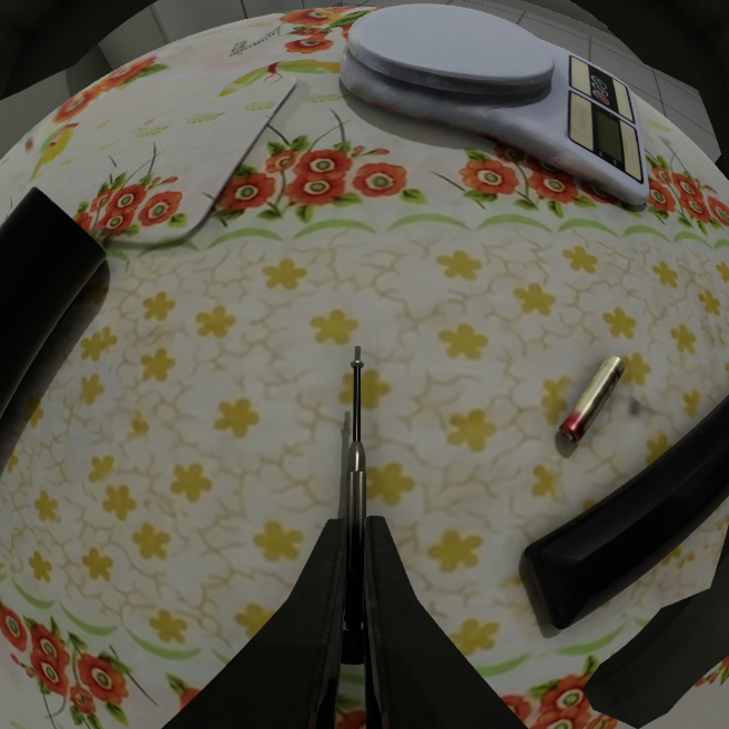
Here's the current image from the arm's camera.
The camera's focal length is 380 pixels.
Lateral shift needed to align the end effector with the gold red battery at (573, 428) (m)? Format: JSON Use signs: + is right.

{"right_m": 0.082}

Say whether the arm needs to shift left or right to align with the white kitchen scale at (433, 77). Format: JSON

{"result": "right"}

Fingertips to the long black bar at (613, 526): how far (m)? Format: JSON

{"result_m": 0.097}

